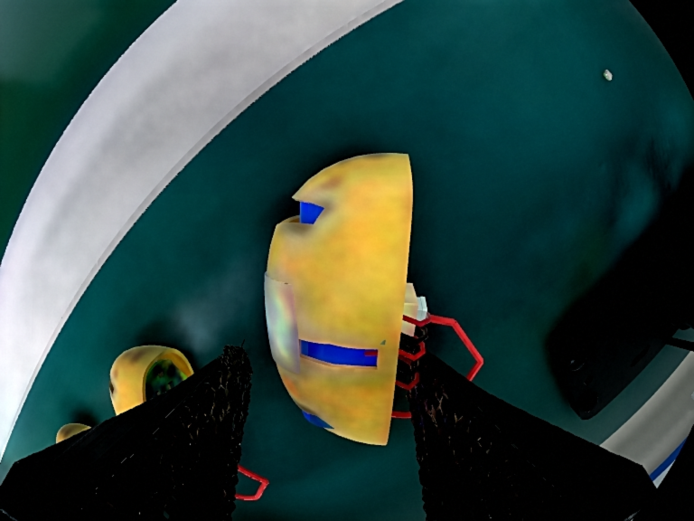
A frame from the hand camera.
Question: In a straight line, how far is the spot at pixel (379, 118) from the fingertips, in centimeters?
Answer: 8 centimeters.

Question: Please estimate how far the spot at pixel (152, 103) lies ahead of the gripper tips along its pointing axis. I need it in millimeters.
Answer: 19 millimeters.

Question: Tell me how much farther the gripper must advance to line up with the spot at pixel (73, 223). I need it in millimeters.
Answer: 13 millimeters.

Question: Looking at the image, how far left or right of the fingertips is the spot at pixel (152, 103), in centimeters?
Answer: Left: 5 centimeters.

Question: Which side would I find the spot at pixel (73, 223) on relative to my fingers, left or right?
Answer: Left.

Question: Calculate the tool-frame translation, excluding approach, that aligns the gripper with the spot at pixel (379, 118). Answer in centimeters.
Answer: Right: 2 centimeters; up: 7 centimeters.

